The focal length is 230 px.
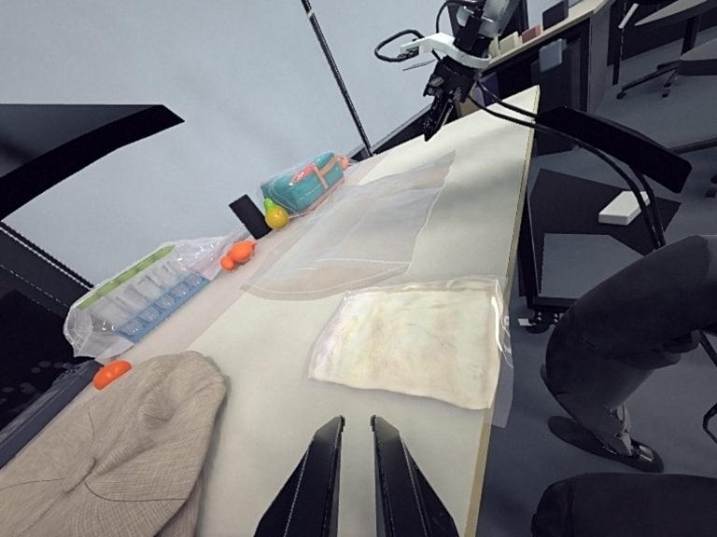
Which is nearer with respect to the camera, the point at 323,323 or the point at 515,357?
the point at 323,323

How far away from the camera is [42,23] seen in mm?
600

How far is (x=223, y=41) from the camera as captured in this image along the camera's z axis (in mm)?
906

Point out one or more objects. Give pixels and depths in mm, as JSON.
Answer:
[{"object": "pale yellow folded cloth", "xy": [447, 329], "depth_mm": 150}, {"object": "yellow-green pear", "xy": [272, 211], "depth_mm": 650}, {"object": "clear plastic bag", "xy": [329, 258], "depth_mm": 258}]

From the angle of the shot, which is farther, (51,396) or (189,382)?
(51,396)

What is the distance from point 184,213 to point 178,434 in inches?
34.18

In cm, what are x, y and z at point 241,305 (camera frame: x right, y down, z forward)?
(-19.2, 6.0, 37.8)

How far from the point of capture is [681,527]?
0.142 meters

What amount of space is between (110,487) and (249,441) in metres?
0.073

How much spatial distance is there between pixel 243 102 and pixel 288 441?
1.220 meters

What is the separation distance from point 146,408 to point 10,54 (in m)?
1.003

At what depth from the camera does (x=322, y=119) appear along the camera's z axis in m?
1.261

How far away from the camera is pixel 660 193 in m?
1.083

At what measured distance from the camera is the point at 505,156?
342mm

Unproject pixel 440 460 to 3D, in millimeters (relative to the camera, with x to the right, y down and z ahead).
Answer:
(40, 93, 112)

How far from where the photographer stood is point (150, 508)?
0.134 metres

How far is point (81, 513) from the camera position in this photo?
0.122m
